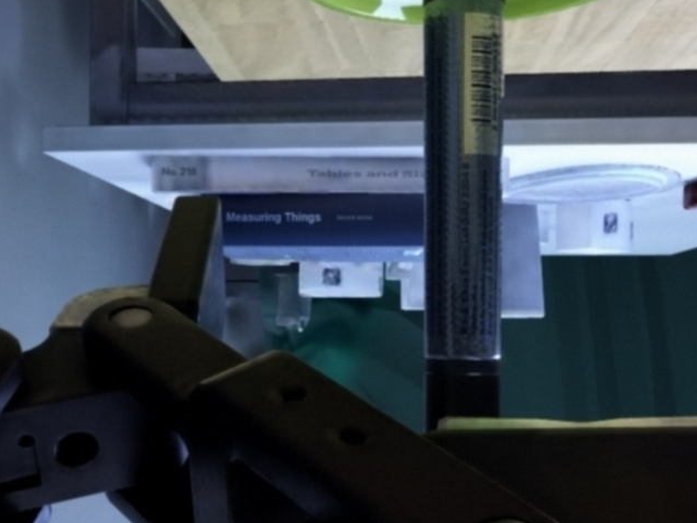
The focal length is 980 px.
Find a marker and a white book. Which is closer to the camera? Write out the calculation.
Marker: at (458, 63), depth: about 21.8 cm
White book: at (335, 174), depth: about 81.8 cm
Compare the depths: 21.8 < 81.8
Closer to the camera: marker
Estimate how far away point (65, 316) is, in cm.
12.7
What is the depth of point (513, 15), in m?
0.255
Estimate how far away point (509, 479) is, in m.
0.094
